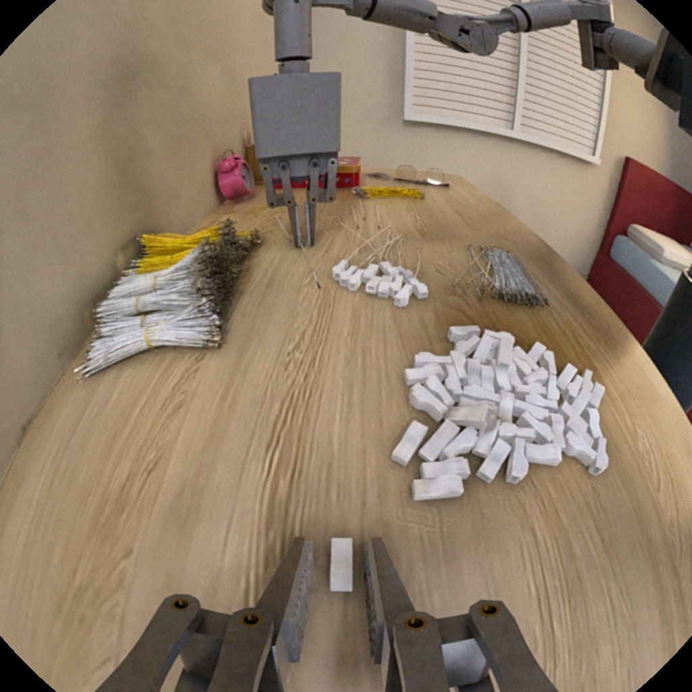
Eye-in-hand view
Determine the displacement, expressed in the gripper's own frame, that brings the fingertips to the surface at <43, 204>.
It's 27.1 centimeters to the left, 22.6 centimeters up and 2.5 centimeters forward in the gripper's frame.
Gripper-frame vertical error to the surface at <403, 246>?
The TCP, moving up or down in the end effector's frame to center on the surface at <403, 246>, needs to go 25.3 centimeters up.
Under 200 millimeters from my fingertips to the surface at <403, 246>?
No
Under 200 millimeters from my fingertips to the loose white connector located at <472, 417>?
Yes
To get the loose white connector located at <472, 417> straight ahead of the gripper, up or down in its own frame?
It's up.
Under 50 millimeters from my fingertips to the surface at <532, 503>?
No
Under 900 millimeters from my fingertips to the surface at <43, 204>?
Yes
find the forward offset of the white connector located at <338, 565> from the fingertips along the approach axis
0.7 centimeters more.
